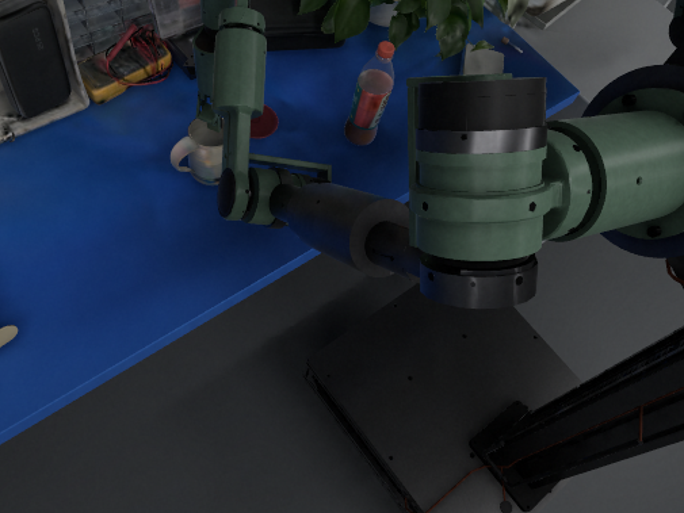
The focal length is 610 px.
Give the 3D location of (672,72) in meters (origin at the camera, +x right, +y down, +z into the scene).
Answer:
(0.271, -0.151, 0.499)

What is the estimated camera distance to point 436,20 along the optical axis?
1.11 meters

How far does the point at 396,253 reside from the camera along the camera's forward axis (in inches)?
19.81

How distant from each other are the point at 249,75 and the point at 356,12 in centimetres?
55.7

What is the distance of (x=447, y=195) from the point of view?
394mm

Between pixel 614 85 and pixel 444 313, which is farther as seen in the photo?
pixel 444 313

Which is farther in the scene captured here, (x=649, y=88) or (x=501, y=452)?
(x=501, y=452)

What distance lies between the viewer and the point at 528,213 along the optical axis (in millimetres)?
391

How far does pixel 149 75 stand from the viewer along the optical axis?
1169 millimetres

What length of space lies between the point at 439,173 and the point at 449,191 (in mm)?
14

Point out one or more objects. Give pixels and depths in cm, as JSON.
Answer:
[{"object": "clear plastic bottle", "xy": [378, 81], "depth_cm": 105.5}, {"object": "yellow multimeter", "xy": [126, 69], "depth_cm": 113.2}]

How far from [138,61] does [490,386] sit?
1055mm

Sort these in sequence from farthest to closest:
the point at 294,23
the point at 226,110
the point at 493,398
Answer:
the point at 493,398
the point at 294,23
the point at 226,110

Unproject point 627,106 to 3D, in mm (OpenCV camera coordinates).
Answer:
(245, -129, 522)

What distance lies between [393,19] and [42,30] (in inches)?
24.88

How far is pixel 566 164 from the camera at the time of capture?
0.42 m

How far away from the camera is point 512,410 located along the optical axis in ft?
4.68

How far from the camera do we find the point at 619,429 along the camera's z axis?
1.01 m
